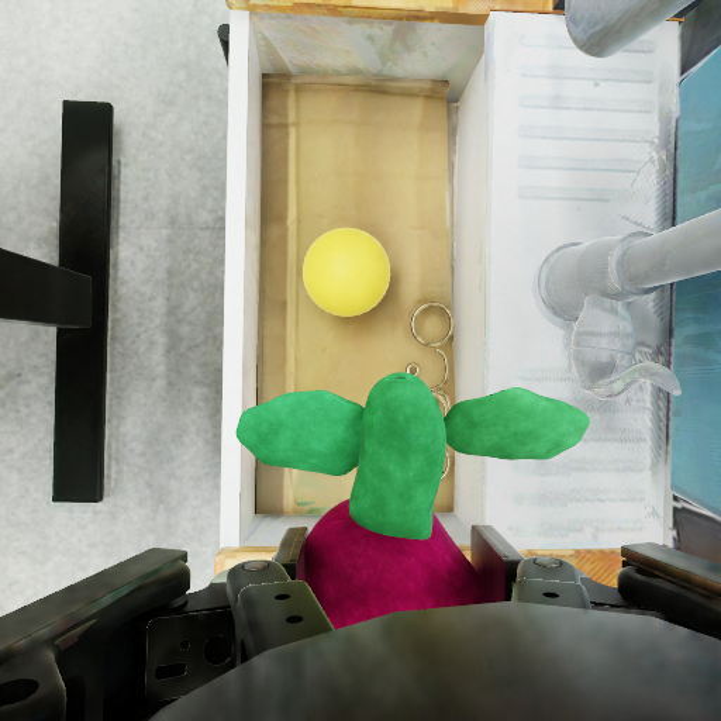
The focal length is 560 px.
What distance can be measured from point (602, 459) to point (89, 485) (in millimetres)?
756

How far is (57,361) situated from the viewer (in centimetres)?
83.6

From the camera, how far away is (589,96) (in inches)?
13.39

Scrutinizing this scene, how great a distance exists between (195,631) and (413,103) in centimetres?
41.1

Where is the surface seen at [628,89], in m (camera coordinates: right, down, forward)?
(0.164, -0.166, 0.342)

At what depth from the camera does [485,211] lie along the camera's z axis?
0.340 meters

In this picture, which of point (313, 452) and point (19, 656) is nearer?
point (19, 656)

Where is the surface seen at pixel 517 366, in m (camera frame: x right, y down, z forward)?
(0.095, 0.004, 0.338)

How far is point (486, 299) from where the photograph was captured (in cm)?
33.7

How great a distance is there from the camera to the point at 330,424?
0.433 feet

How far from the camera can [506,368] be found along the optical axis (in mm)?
337

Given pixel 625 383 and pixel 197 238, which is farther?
pixel 197 238

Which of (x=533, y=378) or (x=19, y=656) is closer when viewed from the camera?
(x=19, y=656)

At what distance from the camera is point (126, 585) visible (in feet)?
0.320

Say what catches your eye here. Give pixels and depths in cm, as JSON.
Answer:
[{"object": "yellow ball", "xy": [340, 283], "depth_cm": 36.5}, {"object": "purple toy vegetable", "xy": [362, 573], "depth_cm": 13.2}, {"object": "metal rings", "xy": [447, 407], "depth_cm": 42.6}]

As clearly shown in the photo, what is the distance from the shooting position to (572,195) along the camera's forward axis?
1.114ft

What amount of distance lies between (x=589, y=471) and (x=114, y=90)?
0.903 metres

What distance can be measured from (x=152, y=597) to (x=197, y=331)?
823 mm
